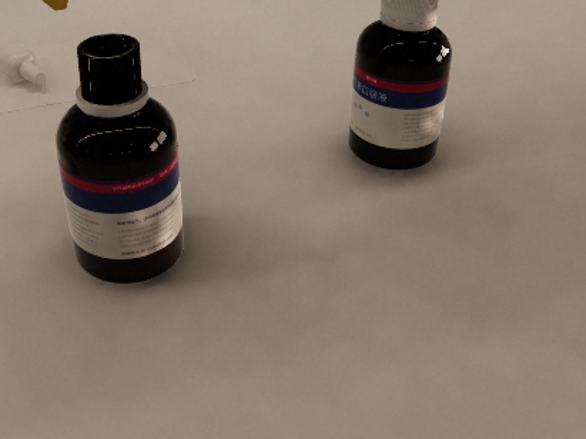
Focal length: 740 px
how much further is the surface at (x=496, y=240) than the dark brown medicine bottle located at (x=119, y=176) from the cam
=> approximately 65 millimeters
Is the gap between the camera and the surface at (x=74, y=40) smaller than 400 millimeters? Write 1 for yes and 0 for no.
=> 0
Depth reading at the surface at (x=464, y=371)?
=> approximately 266 millimeters
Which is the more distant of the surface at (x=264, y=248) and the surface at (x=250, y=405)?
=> the surface at (x=264, y=248)
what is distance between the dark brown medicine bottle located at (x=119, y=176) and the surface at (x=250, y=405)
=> approximately 93 millimeters
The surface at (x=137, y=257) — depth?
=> approximately 288 millimeters
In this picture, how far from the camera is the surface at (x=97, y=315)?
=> approximately 283 millimeters
